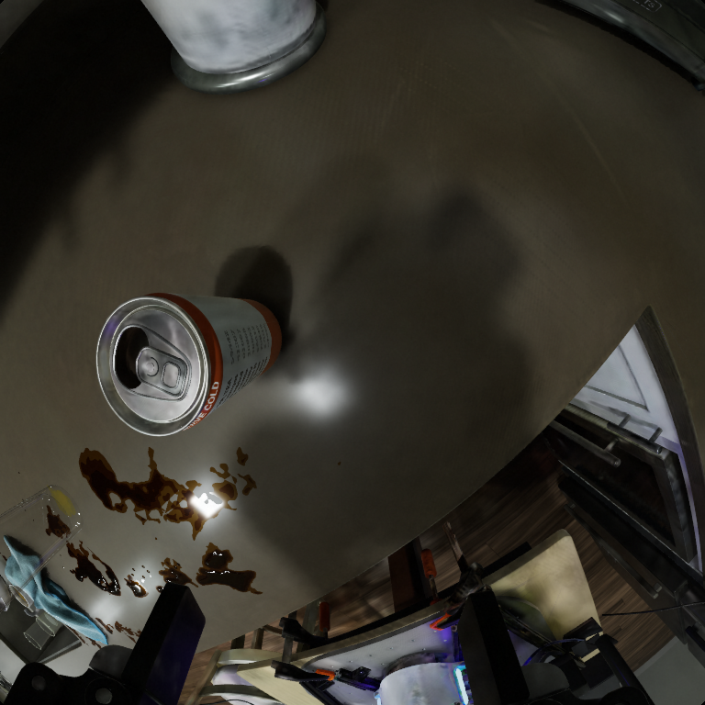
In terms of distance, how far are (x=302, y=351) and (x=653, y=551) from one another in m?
1.187

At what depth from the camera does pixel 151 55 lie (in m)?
0.207

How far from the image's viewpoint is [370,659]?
0.416m

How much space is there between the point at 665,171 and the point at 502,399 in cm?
32.8

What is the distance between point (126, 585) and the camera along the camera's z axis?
11.01 inches

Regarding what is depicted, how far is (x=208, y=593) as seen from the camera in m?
0.278

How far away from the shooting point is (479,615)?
6.7 cm

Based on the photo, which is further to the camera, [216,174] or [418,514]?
[418,514]

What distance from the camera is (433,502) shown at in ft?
0.864

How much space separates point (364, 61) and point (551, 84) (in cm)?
18.0

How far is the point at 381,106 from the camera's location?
222 mm

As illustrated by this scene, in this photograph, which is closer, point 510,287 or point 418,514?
point 510,287

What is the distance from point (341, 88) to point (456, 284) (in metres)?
0.186

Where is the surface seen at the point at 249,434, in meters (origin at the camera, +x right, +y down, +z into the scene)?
(-0.081, 0.064, 0.254)

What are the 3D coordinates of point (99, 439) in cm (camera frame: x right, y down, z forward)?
(-24.0, 8.2, 25.5)

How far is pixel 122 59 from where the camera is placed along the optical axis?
0.675 feet

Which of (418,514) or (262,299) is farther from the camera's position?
(418,514)
